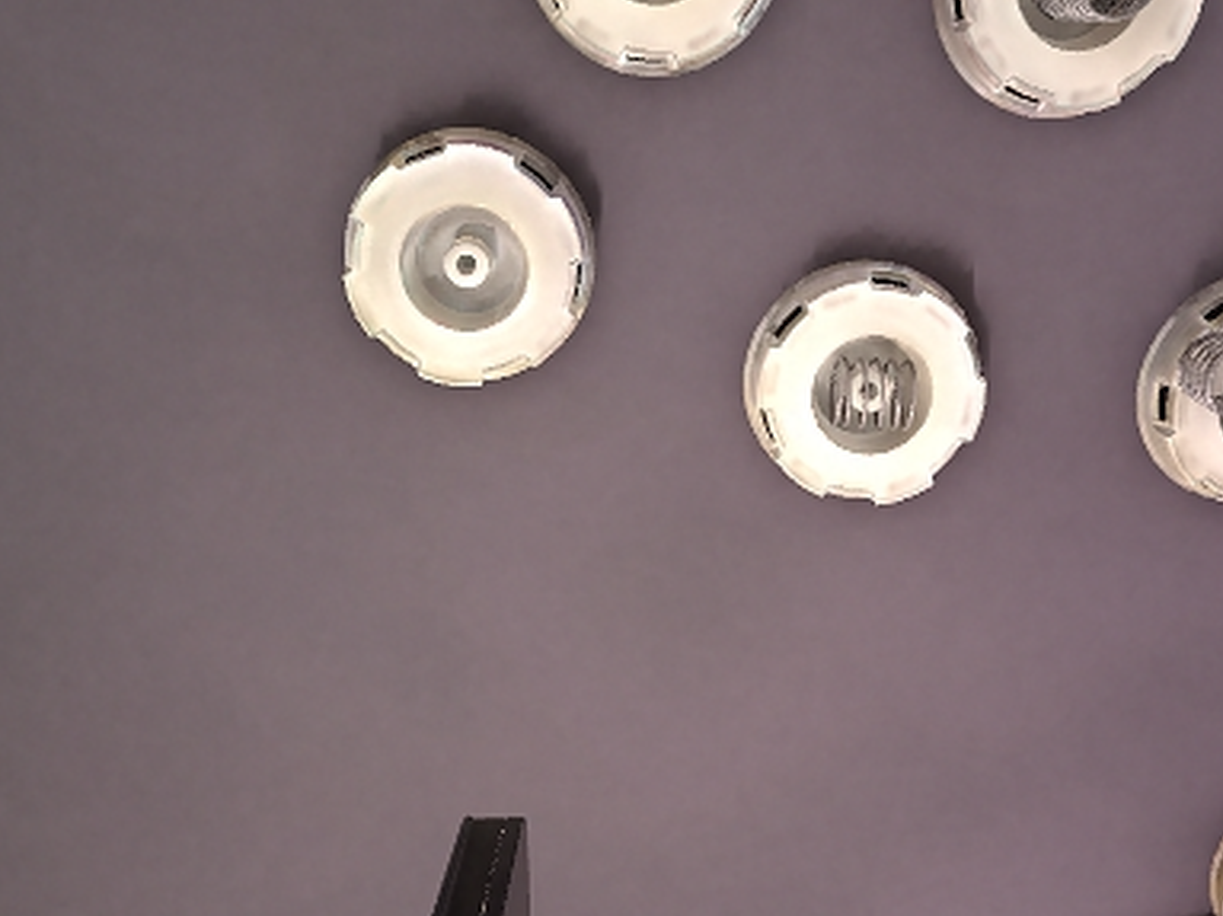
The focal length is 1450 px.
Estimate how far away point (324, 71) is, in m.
0.366
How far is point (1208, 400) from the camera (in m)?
0.370
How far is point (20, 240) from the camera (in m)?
0.378
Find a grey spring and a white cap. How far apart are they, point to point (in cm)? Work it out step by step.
Grey spring: pixel (1189, 384), depth ≈ 38.0 cm
White cap: pixel (426, 269), depth ≈ 38.0 cm
Offset across the image ≈ 20.3 cm
Depth offset = 38.0 − 38.0 = 0.0 cm
Distance = √(offset across the image² + depth offset²) = √(20.3² + 0.0²) = 20.3 cm
